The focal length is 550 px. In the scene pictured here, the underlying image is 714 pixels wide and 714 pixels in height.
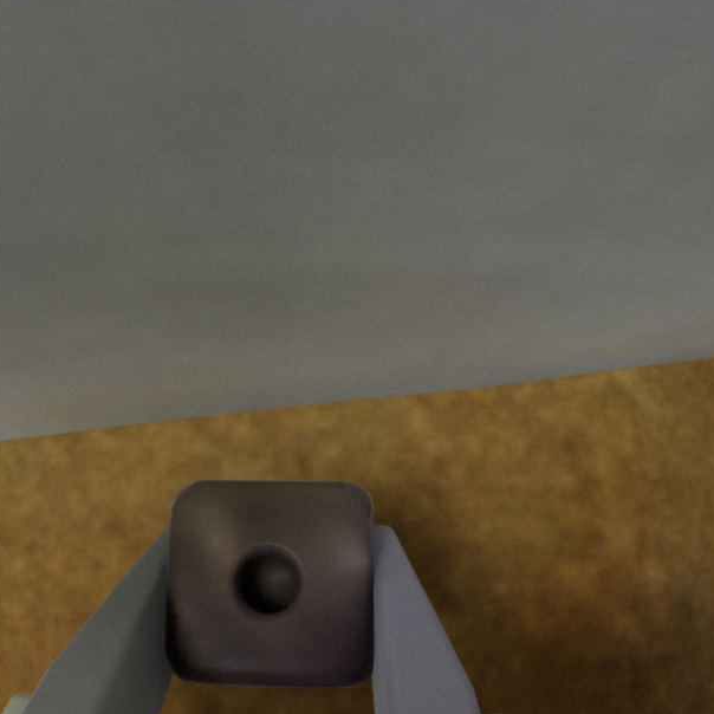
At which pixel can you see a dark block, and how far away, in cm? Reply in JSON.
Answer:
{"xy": [300, 550], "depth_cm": 8.4}

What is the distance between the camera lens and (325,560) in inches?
3.28

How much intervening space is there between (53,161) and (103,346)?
0.067m

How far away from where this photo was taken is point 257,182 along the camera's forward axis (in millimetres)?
84

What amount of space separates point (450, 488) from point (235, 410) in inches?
3.16

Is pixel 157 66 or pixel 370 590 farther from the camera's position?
pixel 370 590

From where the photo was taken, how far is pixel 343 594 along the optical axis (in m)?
0.081

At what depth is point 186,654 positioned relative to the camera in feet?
0.245

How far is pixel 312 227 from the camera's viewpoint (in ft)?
0.321

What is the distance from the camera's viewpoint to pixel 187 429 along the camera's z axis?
0.187 metres

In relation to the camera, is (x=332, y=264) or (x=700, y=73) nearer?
(x=700, y=73)

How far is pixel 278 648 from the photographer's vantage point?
0.076m

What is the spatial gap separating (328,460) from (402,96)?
0.136 metres

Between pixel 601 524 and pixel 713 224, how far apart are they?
118 millimetres

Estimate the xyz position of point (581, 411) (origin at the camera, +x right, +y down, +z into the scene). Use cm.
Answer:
(8.6, 1.9, 19.7)

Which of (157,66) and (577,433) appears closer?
(157,66)

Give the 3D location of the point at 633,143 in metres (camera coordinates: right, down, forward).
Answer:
(0.047, -0.038, 0.081)

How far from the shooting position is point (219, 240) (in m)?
0.097
